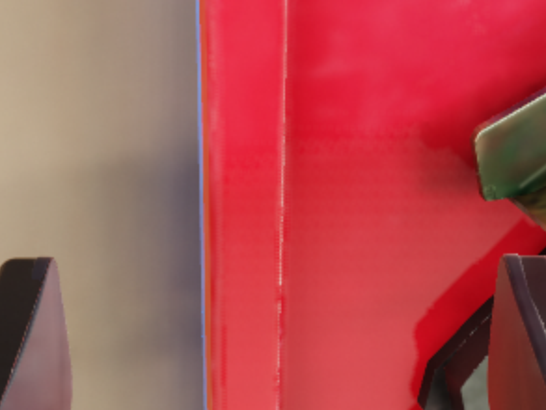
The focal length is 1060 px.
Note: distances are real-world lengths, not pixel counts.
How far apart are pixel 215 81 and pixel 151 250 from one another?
6.9cm

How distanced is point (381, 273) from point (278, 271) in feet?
0.17

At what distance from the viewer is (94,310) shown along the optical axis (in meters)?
0.25

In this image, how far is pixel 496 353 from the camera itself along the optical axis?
130 millimetres

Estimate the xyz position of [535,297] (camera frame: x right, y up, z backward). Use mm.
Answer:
(29, -10, -118)

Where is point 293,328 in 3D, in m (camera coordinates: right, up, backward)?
(0.005, -0.030, -0.260)

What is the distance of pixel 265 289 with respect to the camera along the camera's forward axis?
216 millimetres

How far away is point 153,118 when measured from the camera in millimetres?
237

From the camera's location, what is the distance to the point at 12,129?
0.23 m

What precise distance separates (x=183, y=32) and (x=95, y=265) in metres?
0.06

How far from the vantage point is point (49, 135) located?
23.1 cm

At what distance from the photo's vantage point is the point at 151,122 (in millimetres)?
237

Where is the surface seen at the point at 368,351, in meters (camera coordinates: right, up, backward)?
(0.024, -0.038, -0.271)

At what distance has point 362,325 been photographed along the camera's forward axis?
267 mm

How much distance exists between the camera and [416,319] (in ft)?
0.89
